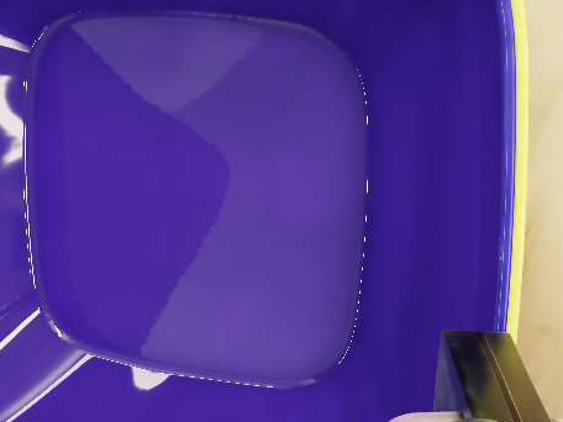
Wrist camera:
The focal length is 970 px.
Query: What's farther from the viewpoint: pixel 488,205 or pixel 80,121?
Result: pixel 80,121
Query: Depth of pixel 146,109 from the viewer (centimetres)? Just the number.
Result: 27.6
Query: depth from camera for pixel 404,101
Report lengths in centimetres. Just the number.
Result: 23.4
